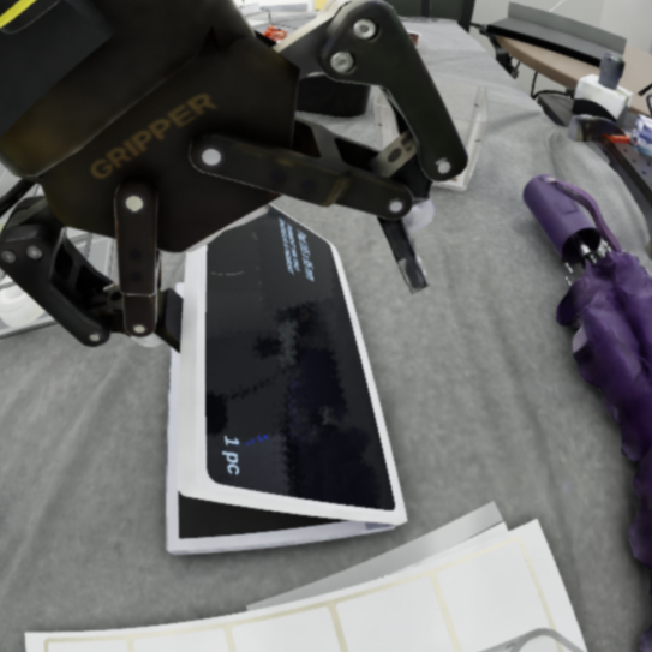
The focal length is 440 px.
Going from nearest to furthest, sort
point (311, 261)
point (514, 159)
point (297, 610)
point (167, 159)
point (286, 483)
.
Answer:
point (167, 159)
point (286, 483)
point (297, 610)
point (311, 261)
point (514, 159)

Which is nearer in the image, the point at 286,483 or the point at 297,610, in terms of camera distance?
the point at 286,483

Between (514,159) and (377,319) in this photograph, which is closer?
(377,319)

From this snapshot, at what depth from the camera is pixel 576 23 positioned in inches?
36.24

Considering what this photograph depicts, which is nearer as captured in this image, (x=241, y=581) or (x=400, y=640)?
(x=400, y=640)

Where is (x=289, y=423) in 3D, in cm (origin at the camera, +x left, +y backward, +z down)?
(1.4, -17.1, 3.8)

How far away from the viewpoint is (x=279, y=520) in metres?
0.203

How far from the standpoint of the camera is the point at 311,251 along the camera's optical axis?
10.85 inches

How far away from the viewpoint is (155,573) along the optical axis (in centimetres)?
19.0

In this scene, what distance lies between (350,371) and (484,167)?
0.313 m

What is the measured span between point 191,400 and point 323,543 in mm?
112

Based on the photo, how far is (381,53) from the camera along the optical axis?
9.3 cm

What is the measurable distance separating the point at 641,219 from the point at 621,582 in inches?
12.90

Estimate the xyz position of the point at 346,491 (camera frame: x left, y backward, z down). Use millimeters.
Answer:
(-9, -172, 67)

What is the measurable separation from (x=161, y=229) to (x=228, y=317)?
0.061 meters

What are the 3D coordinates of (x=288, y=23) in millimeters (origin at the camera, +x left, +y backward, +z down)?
(71, -873, -709)

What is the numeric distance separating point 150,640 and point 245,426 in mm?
128

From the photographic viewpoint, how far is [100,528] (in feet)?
0.665

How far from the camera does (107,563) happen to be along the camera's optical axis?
191 millimetres

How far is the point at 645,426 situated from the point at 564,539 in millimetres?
84

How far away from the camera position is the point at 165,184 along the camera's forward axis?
114 millimetres

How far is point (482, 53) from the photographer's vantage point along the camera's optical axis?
2.364 ft

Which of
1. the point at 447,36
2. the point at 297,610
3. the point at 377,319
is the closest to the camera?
the point at 297,610
